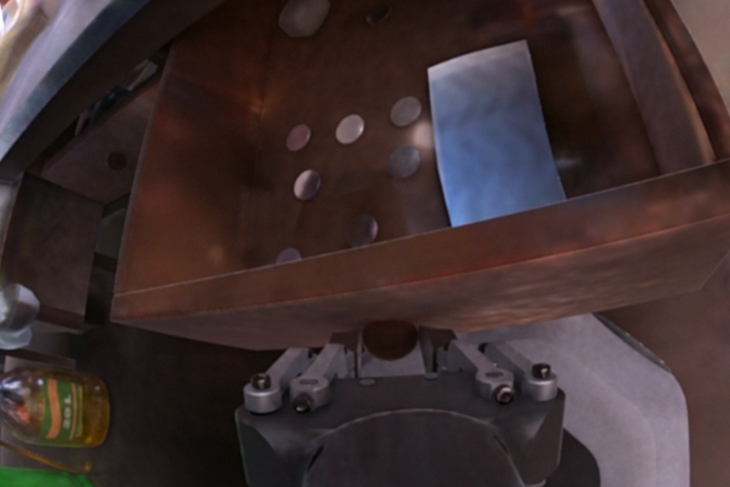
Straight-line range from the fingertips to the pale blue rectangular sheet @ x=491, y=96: 16 centimetres.
